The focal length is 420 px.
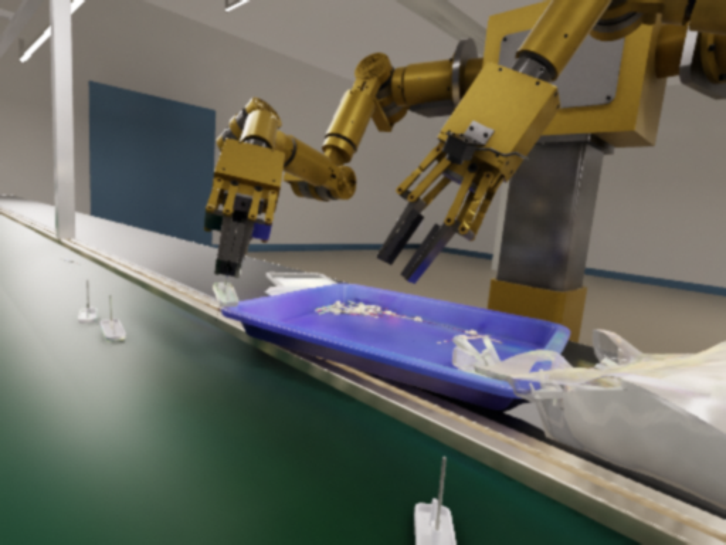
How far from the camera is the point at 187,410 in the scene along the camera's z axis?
334mm

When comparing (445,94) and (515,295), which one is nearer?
(515,295)

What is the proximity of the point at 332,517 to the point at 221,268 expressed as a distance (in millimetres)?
278

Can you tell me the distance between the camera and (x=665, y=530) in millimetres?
225

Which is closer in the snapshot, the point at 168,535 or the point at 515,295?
the point at 168,535

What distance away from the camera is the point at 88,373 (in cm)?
38.5

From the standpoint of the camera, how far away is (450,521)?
0.226 metres

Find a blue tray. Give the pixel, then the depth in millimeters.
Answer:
(411, 341), 501 millimeters

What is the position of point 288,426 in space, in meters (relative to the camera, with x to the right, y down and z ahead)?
(-0.057, 0.117, 0.324)

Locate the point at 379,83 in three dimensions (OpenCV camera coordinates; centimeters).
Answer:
(4.0, -46.4, 104.1)

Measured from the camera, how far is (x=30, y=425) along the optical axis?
0.974ft

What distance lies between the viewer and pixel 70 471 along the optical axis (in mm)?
252

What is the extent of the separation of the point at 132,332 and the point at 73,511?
0.312 m

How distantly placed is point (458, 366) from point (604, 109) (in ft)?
1.972

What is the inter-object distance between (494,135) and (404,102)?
705mm

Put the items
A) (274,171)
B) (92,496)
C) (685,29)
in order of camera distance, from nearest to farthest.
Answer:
1. (92,496)
2. (274,171)
3. (685,29)

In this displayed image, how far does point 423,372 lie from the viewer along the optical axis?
1.122ft

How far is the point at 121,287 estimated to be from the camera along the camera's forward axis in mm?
729
